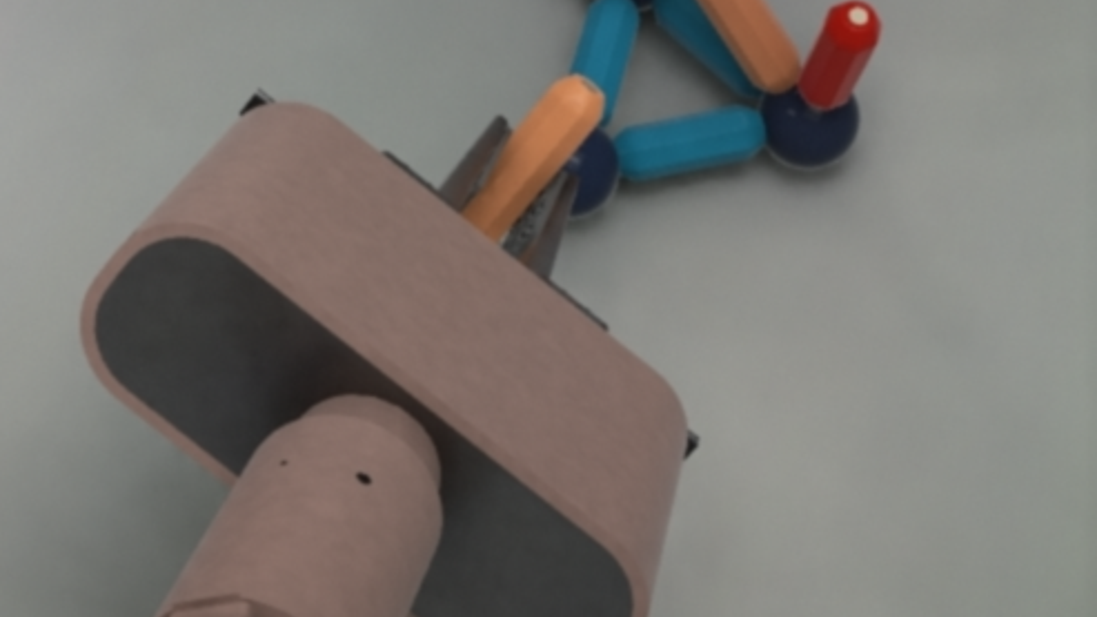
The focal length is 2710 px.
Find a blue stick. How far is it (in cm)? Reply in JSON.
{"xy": [664, 150], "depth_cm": 88.7}
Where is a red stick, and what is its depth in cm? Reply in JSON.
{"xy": [833, 85], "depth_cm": 86.2}
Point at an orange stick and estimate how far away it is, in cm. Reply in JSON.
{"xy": [762, 36], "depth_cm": 87.5}
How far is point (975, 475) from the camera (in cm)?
86.3
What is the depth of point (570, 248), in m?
0.90
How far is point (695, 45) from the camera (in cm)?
90.9
